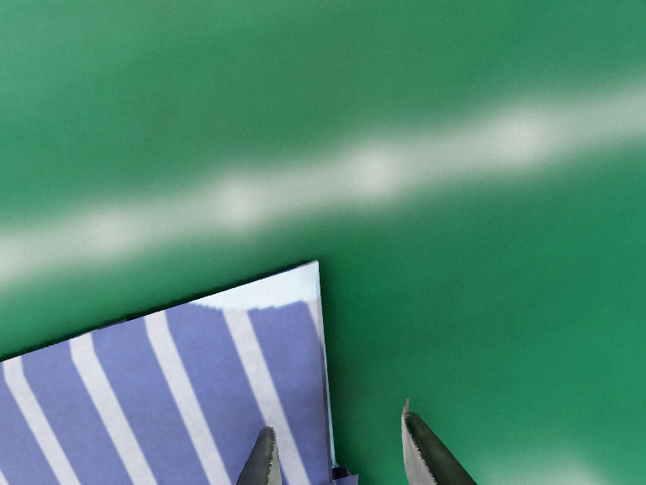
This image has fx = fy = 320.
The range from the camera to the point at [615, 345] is 118 millimetres.
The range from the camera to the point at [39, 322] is 104 millimetres.
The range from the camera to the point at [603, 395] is 123 millimetres.
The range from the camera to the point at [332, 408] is 119 millimetres.
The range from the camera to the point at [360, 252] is 105 millimetres.
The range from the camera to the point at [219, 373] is 101 millimetres.
